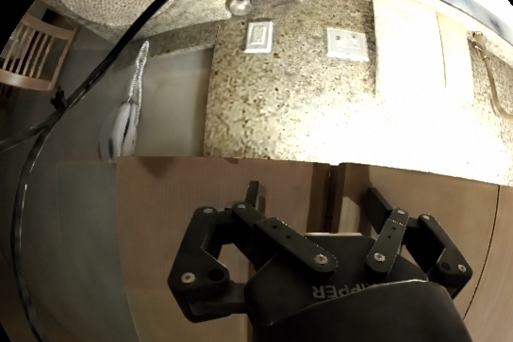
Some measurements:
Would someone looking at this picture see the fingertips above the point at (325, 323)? yes
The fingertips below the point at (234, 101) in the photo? yes
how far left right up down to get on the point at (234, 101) left by 14.1 centimetres and up by 5.9 centimetres
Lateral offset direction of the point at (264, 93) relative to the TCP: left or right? left
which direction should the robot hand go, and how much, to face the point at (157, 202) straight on left by 17.0 centimetres and down by 3.5 centimetres
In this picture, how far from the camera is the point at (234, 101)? around 50.2 centimetres
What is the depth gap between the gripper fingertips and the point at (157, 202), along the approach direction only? around 2.9 centimetres
